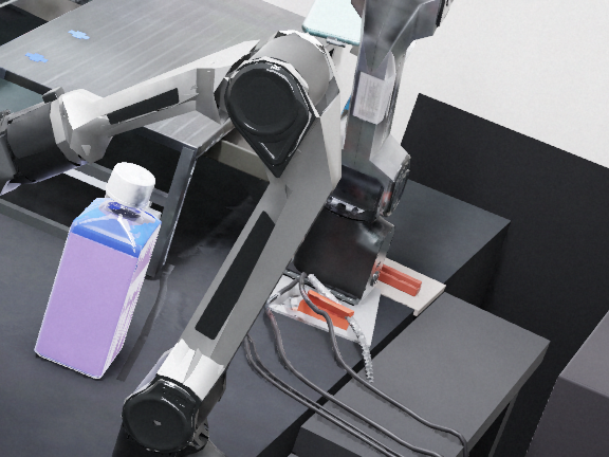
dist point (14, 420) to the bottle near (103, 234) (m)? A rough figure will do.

About 0.2 metres apart.

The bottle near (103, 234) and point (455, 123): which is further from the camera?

Point (455, 123), by depth.

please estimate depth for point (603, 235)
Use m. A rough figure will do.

I'd estimate 2.4 metres.

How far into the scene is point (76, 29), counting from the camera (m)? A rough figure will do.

That's 2.1 metres.

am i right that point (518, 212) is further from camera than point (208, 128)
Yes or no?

Yes

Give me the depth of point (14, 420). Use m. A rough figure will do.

The depth is 1.6 metres.

